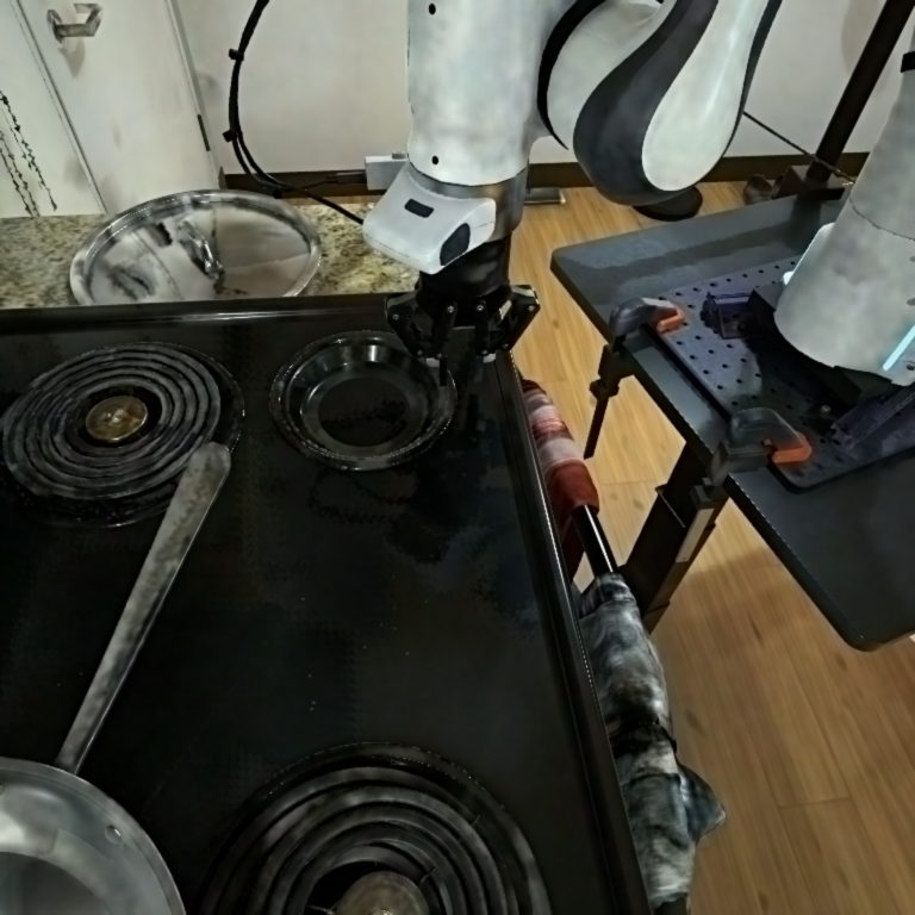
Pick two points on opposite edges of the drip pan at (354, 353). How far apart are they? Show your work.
Physical size ≈ 18.4 cm
Edge pixels: (269, 400), (457, 400)
Apparent size = 457 - 269 = 188 px
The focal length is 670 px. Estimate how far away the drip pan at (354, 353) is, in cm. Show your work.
Distance = focal length · physical size / apparent size = 670 · 18.4 / 188 = 65.6 cm
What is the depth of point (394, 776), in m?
0.43
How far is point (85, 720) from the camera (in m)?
0.40
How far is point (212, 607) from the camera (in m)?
0.52
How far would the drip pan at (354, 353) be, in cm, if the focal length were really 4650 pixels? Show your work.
Distance = focal length · physical size / apparent size = 4650 · 18.4 / 188 = 455.1 cm
